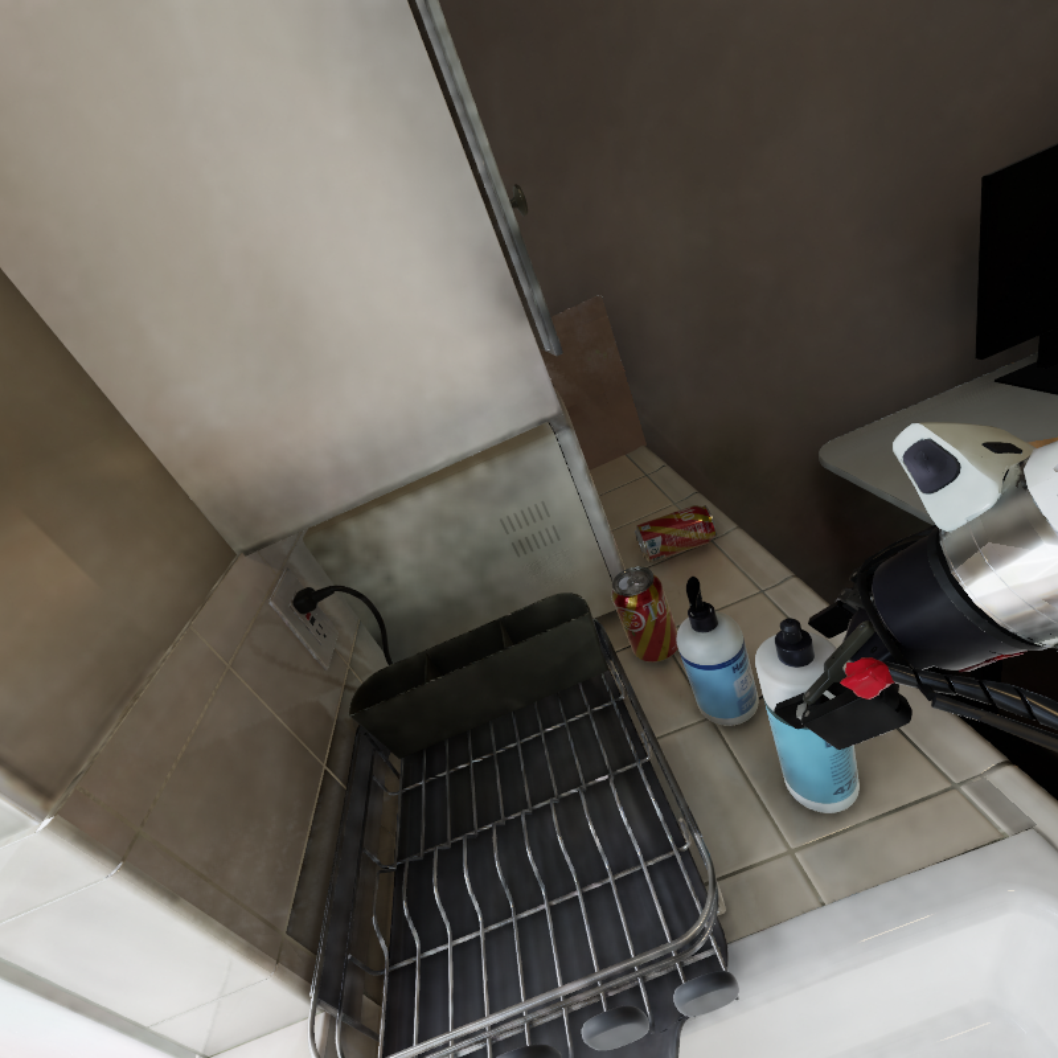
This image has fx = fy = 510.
Q: I'd like the real length of the utensil holder, please. [centimeters] Round it.
A: 29 centimeters.
Q: What's the utensil holder's width, in centimeters? Round it.
A: 11 centimeters.
Q: So how far is the utensil holder seen at (493, 665) from the dish rack seen at (594, 956), in centimeters? Round it.
A: 27 centimeters.
Q: Say how far the red can seen at (657, 636) is from the small bottle seen at (737, 700). [centimeters] Round it.
A: 13 centimeters.
Q: Tell me: the dish rack seen at (594, 956) or the utensil holder, which is nearer the camera?
A: The dish rack.
